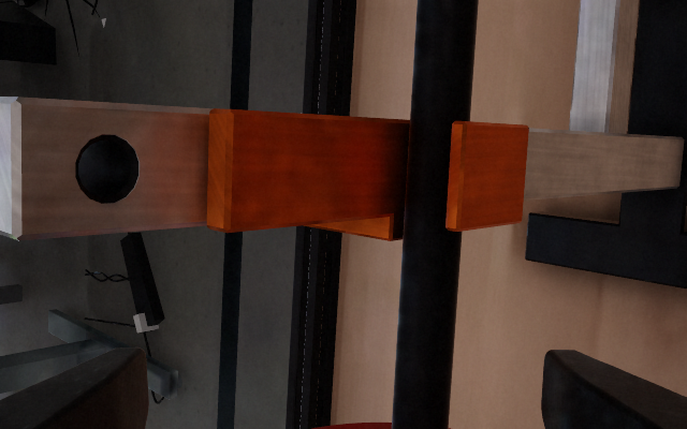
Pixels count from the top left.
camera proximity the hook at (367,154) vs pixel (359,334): The hook at (367,154).
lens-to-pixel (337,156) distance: 0.14 metres.
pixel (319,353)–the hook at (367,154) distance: 0.31 metres.
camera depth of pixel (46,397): 0.08 metres.
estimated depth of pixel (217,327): 1.92 metres.
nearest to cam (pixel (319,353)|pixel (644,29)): Pixel (644,29).
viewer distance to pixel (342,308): 0.44 metres.
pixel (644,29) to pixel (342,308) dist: 0.23 metres.
